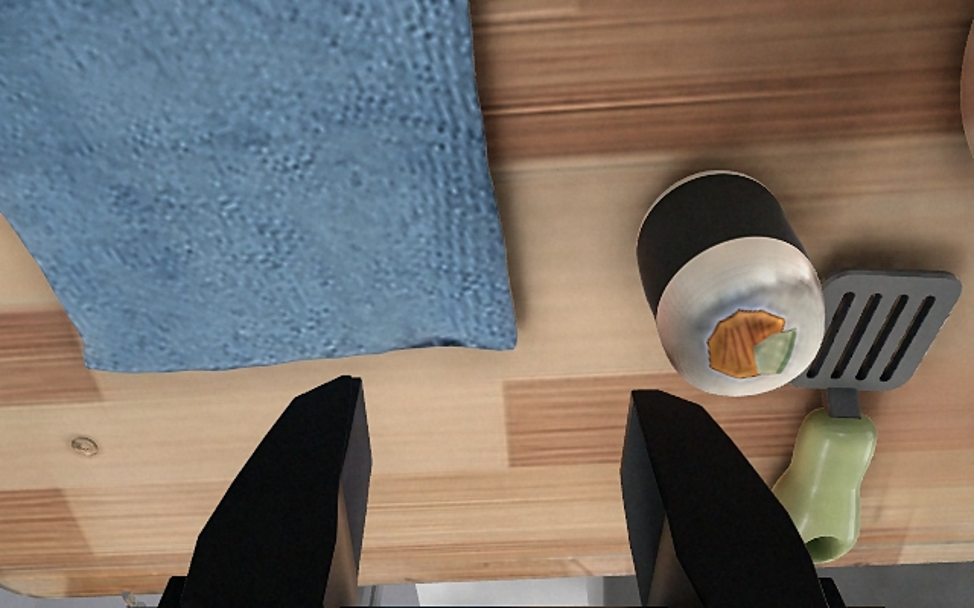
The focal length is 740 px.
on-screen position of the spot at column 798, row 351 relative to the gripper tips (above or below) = above
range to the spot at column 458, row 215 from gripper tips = 0.050 metres
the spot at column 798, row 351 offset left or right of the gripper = right 0.056 metres
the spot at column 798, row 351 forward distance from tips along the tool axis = 0.012 metres
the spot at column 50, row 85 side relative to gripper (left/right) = left
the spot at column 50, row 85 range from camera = 0.145 metres
